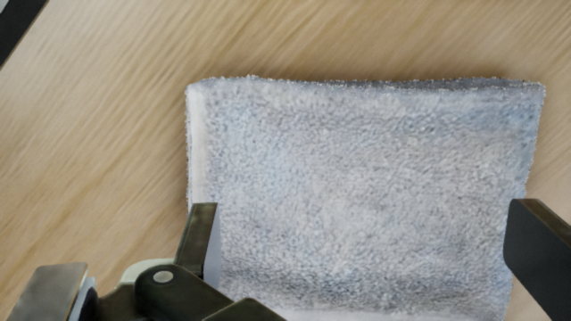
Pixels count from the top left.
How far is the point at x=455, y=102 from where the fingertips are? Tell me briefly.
0.104m.
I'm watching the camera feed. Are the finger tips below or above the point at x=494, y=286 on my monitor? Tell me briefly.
In the 2D image, the finger tips are above the point at x=494, y=286.
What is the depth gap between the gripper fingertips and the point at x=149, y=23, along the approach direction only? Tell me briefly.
0.114m forward.
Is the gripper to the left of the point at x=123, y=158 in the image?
no
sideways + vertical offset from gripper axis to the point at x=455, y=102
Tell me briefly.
Move the gripper 0.059m right and 0.015m up.
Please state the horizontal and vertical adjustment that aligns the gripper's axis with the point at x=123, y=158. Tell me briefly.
It's 0.104m left and 0.020m down.
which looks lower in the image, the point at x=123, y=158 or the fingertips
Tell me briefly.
In the image, the fingertips appear lower than the point at x=123, y=158.
